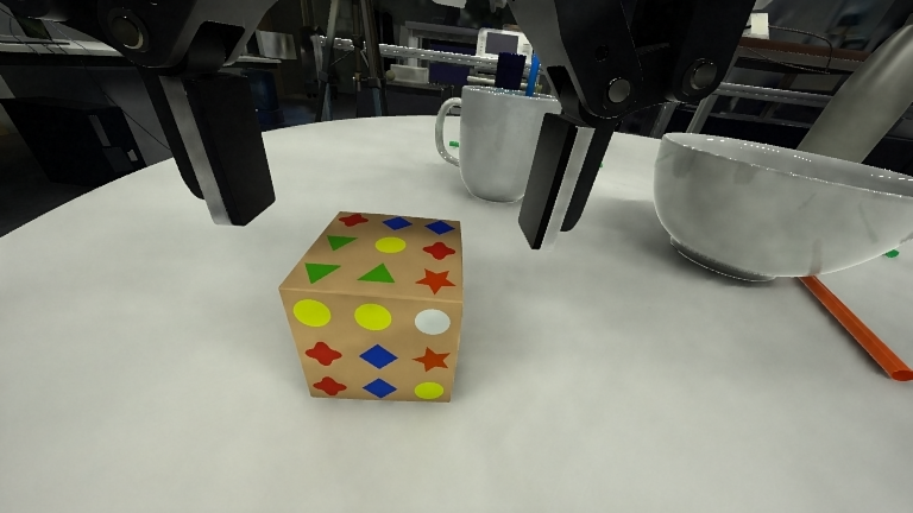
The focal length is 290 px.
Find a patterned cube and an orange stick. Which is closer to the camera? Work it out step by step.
Patterned cube: at (396, 290), depth ≈ 8.7 cm
Orange stick: at (900, 374), depth ≈ 15.3 cm
Depths: 8.7 < 15.3
Closer: patterned cube
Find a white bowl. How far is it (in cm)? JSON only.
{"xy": [864, 207], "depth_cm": 15.1}
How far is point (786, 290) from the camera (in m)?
0.215
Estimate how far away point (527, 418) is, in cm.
11.4
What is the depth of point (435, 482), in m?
0.094
